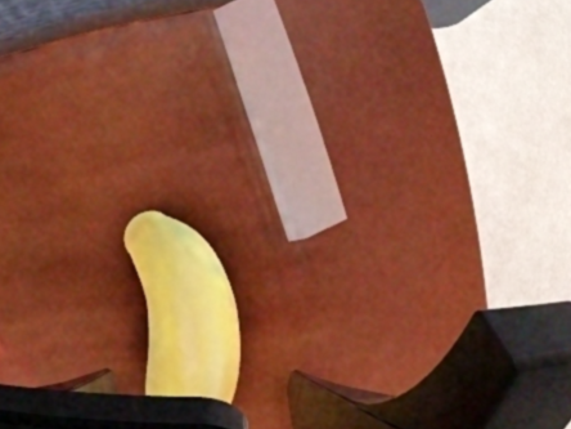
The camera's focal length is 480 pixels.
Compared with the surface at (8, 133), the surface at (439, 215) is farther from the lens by 3 centimeters.
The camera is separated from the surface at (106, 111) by 16 centimeters.
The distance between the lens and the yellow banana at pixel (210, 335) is 15 centimeters.
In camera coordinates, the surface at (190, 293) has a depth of 15 centimeters.
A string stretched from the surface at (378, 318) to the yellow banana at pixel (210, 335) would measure 7 centimeters.
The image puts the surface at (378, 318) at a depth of 18 centimeters.
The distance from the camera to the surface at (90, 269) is 16 centimeters.
